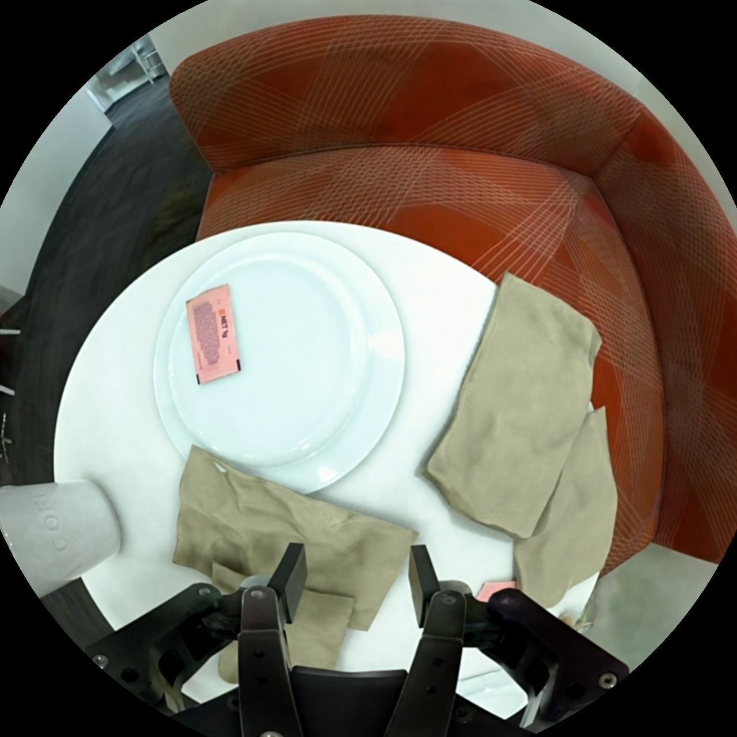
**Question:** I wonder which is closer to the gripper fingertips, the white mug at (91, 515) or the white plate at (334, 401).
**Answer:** the white plate

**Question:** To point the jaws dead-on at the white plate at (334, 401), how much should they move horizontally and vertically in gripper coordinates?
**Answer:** left 1.4 centimeters / up 7.6 centimeters

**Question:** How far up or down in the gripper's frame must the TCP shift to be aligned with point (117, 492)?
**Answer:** down 1.6 centimeters

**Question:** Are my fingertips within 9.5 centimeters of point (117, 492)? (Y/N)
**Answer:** N

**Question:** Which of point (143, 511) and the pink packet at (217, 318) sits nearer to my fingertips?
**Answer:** the pink packet at (217, 318)

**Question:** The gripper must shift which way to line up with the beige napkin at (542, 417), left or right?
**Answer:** right

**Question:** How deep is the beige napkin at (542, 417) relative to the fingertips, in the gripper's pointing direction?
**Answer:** approx. 4.3 centimeters

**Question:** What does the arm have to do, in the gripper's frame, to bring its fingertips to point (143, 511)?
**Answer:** left 18.6 centimeters / down 2.6 centimeters / forward 4.6 centimeters

